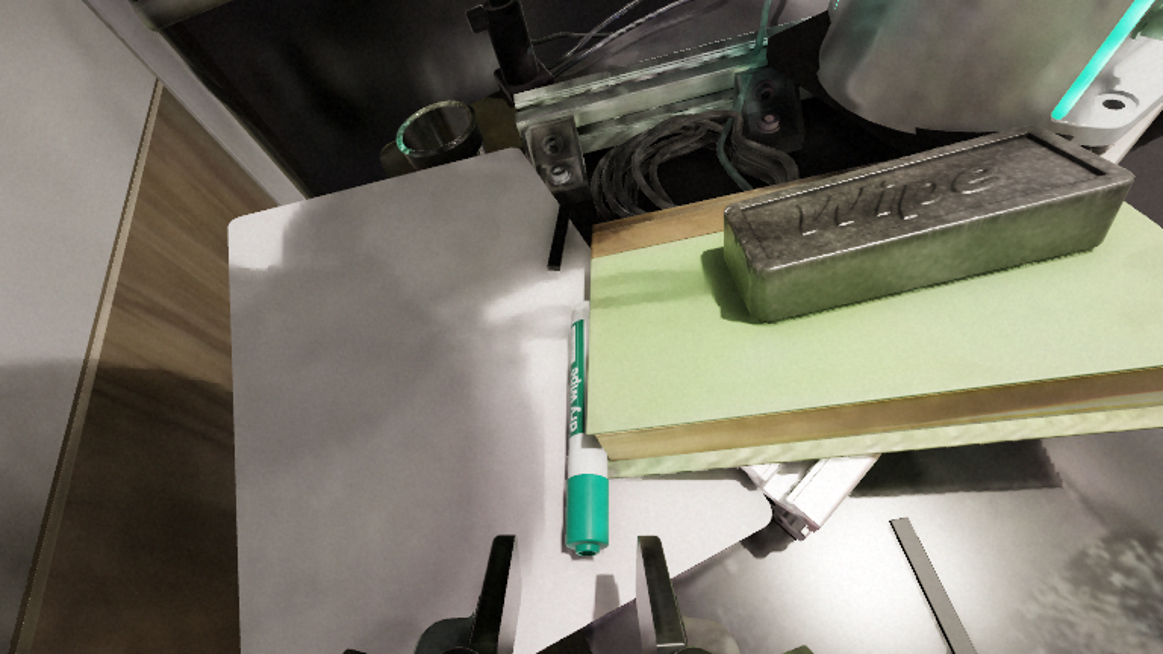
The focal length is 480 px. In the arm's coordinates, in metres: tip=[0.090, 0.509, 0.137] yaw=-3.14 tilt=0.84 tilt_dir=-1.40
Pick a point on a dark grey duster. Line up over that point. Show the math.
Dark grey duster: pixel (798, 268)
Where the gripper would land: (602, 572)
Error right in the image ≈ 0.082 m
Error up in the image ≈ 0.092 m
Image right, in the arm's axes = (cos(yaw), sin(yaw)) = (cos(-3.14), sin(-3.14)) = (-1.000, -0.002)
Image up, in the arm's axes = (-sin(yaw), cos(yaw)) = (0.002, -1.000)
Move = error right × image right + error up × image up = 0.082 × (-1.000, -0.002) + 0.092 × (0.002, -1.000) = (-0.082, -0.092) m
New position = tip + move = (0.090, 0.509) + (-0.082, -0.092) = (0.008, 0.417) m
Distance to move = √((-0.082)² + (-0.092)²) = 0.123 m
Lined up already (within 0.02 m)? 0.123 ≥ 0.02, so no
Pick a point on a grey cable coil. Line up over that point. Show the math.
Grey cable coil: pixel (771, 167)
Where the gripper would land: (602, 572)
Error right in the image ≈ 0.116 m
Error up in the image ≈ 0.244 m
Image right, in the arm's axes = (cos(yaw), sin(yaw)) = (cos(-3.14), sin(-3.14)) = (-1.000, -0.002)
Image up, in the arm's axes = (-sin(yaw), cos(yaw)) = (0.002, -1.000)
Move = error right × image right + error up × image up = 0.116 × (-1.000, -0.002) + 0.244 × (0.002, -1.000) = (-0.116, -0.244) m
New position = tip + move = (0.090, 0.509) + (-0.116, -0.244) = (-0.026, 0.265) m
Distance to move = √((-0.116)² + (-0.244)²) = 0.270 m
Lined up already (within 0.02 m)? 0.270 ≥ 0.02, so no
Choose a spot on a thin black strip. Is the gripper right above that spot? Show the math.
Thin black strip: pixel (553, 259)
Where the gripper would land: (602, 572)
Error right in the image ≈ -0.026 m
Error up in the image ≈ 0.163 m
Image right, in the arm's axes = (cos(yaw), sin(yaw)) = (cos(-3.14), sin(-3.14)) = (-1.000, -0.002)
Image up, in the arm's axes = (-sin(yaw), cos(yaw)) = (0.002, -1.000)
Move = error right × image right + error up × image up = -0.026 × (-1.000, -0.002) + 0.163 × (0.002, -1.000) = (0.026, -0.163) m
New position = tip + move = (0.090, 0.509) + (0.026, -0.163) = (0.116, 0.346) m
Distance to move = √(0.026² + (-0.163)²) = 0.165 m
Lined up (within 0.02 m)? 0.165 ≥ 0.02, so no
